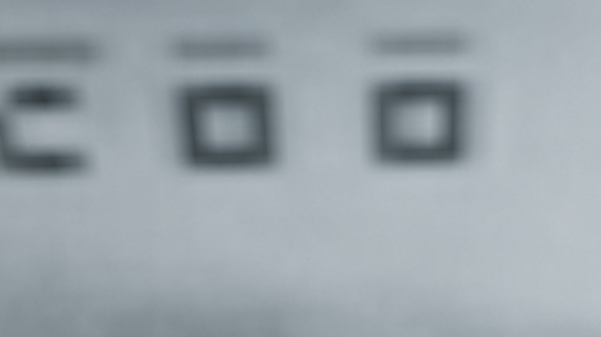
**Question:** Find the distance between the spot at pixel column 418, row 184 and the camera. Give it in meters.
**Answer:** 0.062 m

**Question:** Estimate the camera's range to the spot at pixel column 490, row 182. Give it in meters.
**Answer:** 0.062 m

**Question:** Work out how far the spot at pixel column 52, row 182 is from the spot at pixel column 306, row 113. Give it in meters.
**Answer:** 0.017 m

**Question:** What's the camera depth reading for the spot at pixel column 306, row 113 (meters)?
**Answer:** 0.061 m

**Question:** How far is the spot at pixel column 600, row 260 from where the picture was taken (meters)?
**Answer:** 0.064 m

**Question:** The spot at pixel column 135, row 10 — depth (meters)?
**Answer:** 0.059 m

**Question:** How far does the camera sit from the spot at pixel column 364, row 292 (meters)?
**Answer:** 0.065 m

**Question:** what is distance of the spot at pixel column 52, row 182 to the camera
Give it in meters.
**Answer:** 0.064 m

